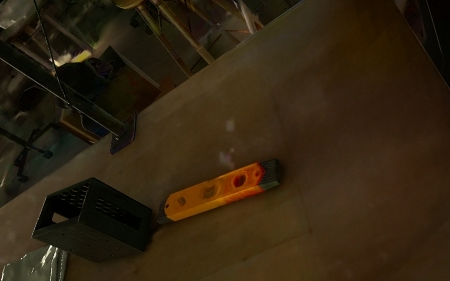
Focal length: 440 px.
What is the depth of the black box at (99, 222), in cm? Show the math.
Physical size ≈ 19.4 cm
Opposite edges: (44, 200), (146, 241)
Size in the image = √((146 − 44)² + (241 − 200)²) = 110 px
Depth = focal length × physical size / size in the image = 440 × 19.4 / 110 = 77.6 cm
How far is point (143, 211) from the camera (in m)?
0.75
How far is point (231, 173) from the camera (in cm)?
66.2
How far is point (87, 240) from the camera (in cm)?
70.6
